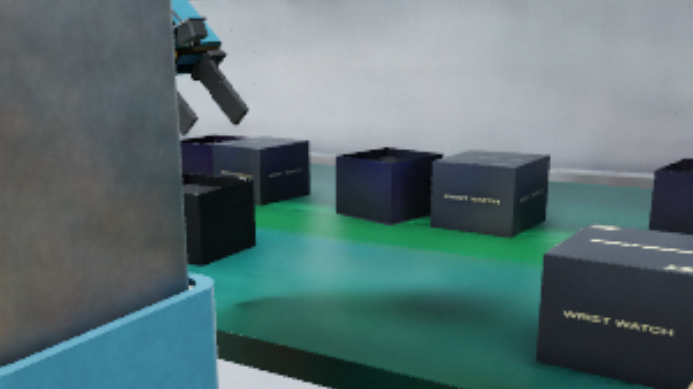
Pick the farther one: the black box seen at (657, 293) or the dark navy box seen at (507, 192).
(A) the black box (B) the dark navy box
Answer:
(B)
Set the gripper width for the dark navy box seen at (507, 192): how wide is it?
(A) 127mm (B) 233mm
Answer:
(A)
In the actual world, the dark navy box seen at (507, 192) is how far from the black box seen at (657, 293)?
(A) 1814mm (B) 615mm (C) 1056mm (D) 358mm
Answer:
(D)
